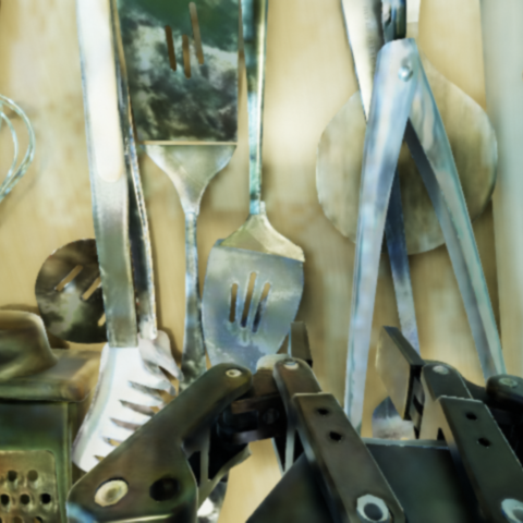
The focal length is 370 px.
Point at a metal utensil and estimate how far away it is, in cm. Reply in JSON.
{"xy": [251, 240], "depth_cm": 22.7}
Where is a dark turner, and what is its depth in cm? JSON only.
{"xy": [179, 107], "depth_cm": 20.1}
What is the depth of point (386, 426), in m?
0.258
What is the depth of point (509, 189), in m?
0.206
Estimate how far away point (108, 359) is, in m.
0.207
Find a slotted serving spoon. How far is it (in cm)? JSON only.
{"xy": [83, 316], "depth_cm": 23.9}
